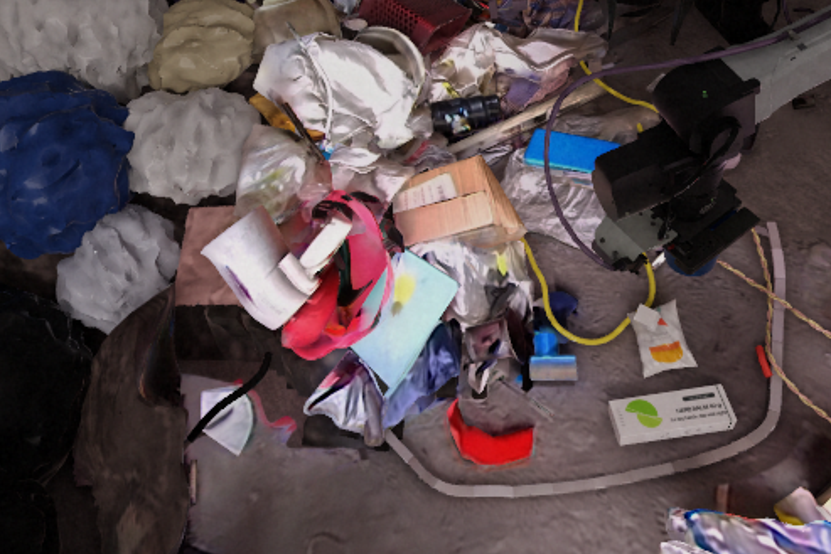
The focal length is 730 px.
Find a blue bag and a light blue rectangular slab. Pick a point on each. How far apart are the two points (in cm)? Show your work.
Blue bag: at (19, 182), depth ≈ 101.7 cm
Light blue rectangular slab: at (420, 307), depth ≈ 98.9 cm
Difference across the image ≈ 58.0 cm
Depth difference = 101.7 - 98.9 = 2.8 cm
Distance = √(difference across the image² + depth difference²) = √(58.0² + 2.8²) = 58.1 cm
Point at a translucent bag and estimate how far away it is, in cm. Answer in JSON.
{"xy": [277, 154], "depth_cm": 113.4}
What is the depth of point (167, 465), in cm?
80.6
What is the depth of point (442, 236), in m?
1.02
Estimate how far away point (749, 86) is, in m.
0.64
